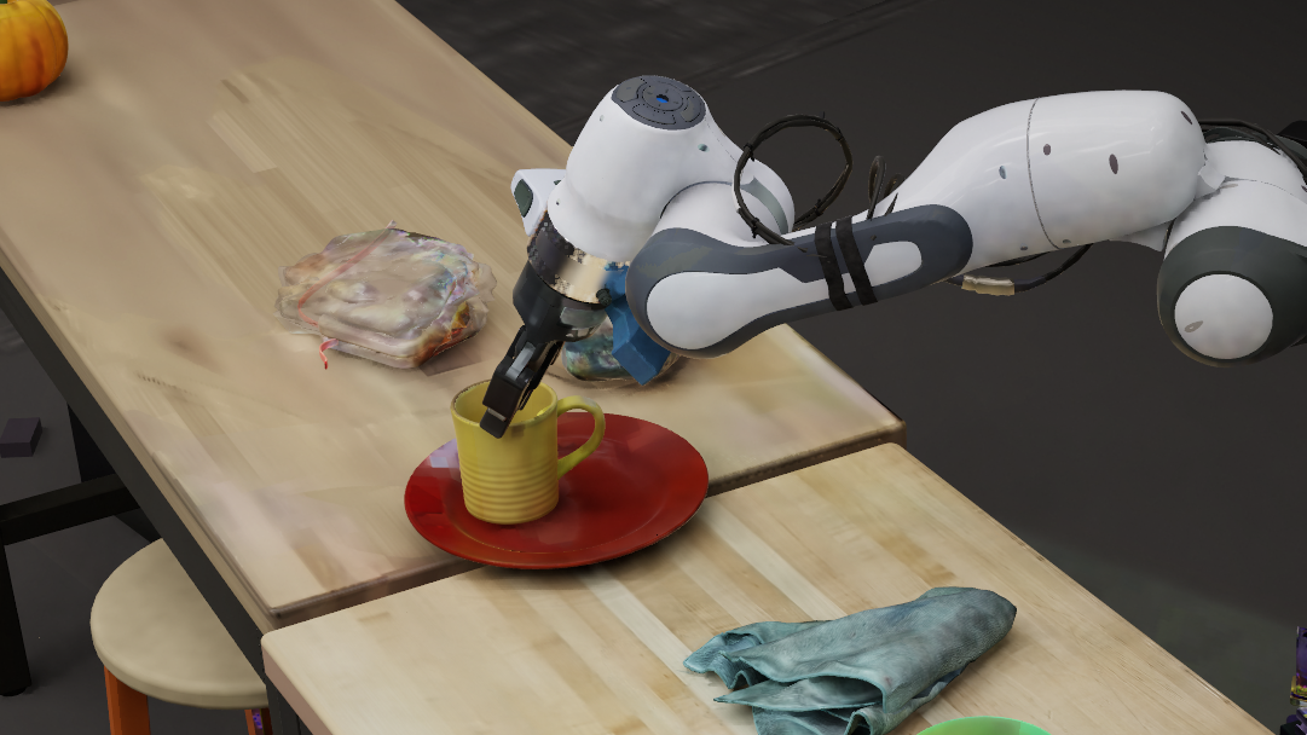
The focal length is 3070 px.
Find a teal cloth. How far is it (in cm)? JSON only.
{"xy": [787, 673], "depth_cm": 233.9}
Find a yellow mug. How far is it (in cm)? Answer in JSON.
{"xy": [522, 456], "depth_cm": 256.7}
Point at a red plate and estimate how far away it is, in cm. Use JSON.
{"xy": [657, 498], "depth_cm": 261.8}
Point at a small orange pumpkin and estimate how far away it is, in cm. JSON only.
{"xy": [6, 52], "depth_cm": 345.0}
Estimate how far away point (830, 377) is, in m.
2.796
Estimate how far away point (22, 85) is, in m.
3.484
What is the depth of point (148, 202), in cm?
324.3
